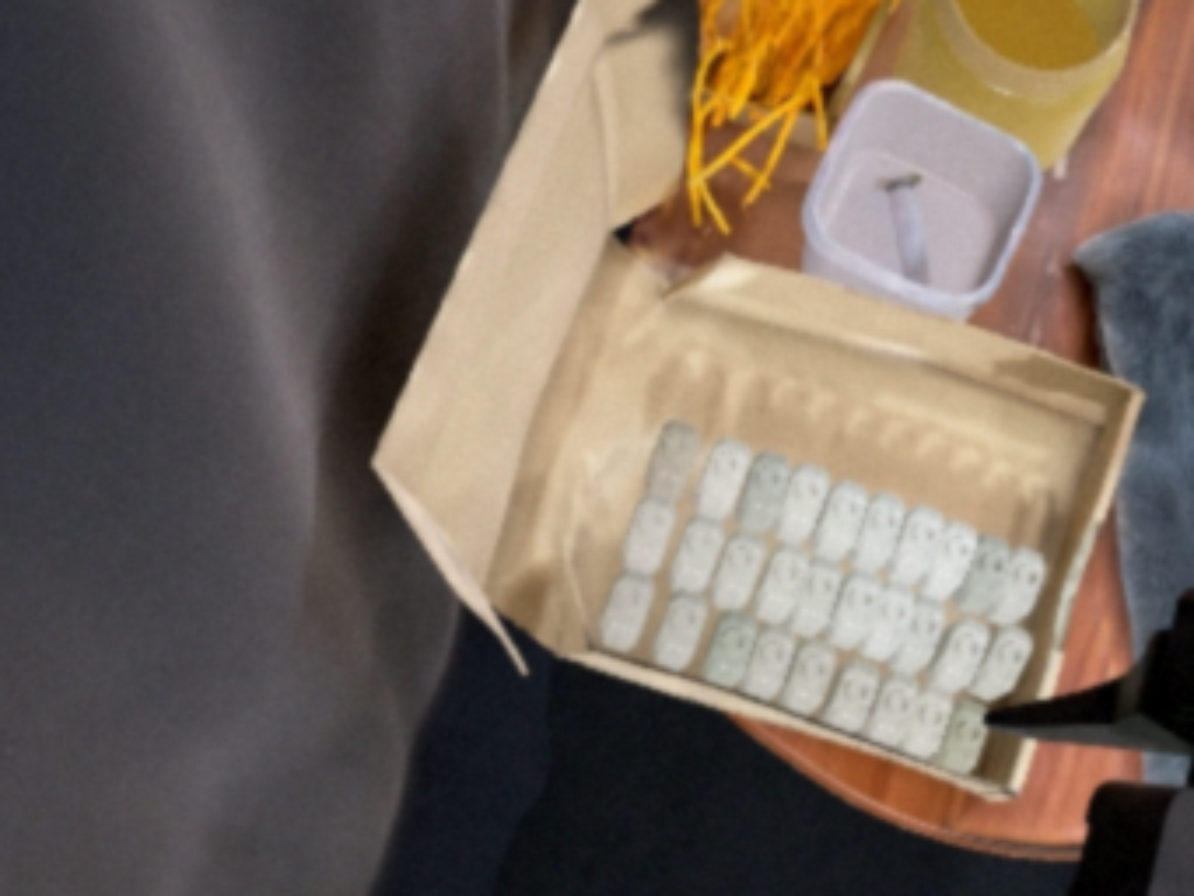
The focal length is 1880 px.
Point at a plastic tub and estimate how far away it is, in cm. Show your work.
Pixel: (884, 131)
Opposite edges: (819, 161), (1015, 251)
Size in pixels = sqrt((1015 - 819)^2 + (251 - 161)^2) = 216 px
Physical size ≈ 10.1 cm
Distance from the camera = focal length * physical size / size in pixels = 1880 * 10.1 / 216 = 87.9 cm
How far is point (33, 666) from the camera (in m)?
0.449
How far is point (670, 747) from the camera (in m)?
1.394
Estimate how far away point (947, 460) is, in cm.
93.8
